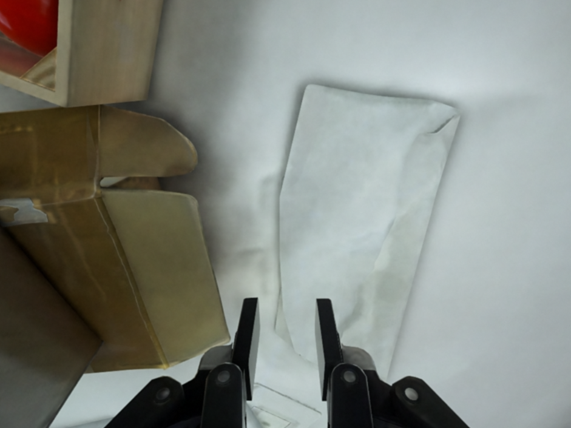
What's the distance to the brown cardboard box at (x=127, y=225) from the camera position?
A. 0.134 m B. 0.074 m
A
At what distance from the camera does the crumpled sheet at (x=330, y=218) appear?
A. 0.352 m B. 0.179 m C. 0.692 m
B
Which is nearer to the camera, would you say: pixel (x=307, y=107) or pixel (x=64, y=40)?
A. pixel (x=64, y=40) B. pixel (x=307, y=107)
A
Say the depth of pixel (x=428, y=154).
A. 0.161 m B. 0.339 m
A
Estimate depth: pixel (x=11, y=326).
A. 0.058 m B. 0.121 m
B
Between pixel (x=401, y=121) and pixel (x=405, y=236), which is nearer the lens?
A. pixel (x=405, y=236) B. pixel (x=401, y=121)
B
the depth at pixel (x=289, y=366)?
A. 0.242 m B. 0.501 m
A
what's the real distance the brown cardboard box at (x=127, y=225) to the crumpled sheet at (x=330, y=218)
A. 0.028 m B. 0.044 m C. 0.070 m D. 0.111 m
D
